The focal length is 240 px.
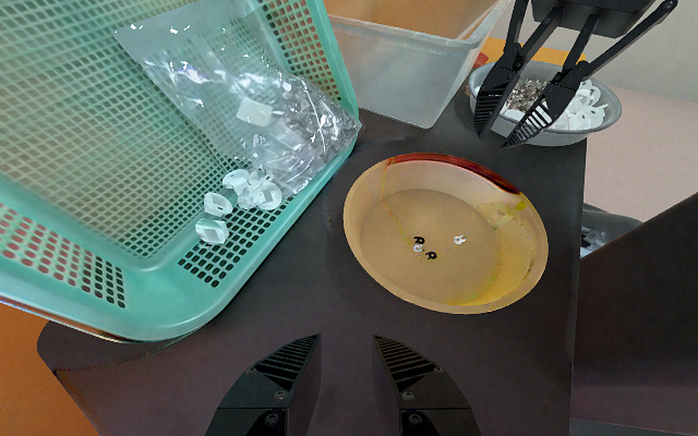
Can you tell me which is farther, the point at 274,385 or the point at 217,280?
the point at 217,280

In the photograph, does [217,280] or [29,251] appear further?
[217,280]

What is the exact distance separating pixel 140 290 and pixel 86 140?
151 mm

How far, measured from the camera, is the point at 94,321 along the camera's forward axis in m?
0.173

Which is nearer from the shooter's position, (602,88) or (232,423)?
(232,423)

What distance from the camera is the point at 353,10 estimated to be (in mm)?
500

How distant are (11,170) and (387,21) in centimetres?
65.5

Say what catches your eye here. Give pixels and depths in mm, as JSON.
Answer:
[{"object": "round yellow tub", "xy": [376, 234], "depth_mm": 302}, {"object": "white housing", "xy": [263, 198], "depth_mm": 322}]

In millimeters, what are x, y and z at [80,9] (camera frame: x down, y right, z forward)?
(-186, -239, 216)

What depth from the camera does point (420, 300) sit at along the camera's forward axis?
207mm

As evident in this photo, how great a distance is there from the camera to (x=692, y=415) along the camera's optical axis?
0.753 ft

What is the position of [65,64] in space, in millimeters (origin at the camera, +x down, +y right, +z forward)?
(-135, -249, 214)

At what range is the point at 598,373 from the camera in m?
0.266

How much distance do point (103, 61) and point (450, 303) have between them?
41.6 cm

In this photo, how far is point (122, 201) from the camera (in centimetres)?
25.5

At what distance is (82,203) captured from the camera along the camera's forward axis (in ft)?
0.762

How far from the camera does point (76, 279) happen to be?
0.184 m

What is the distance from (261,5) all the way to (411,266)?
0.377m
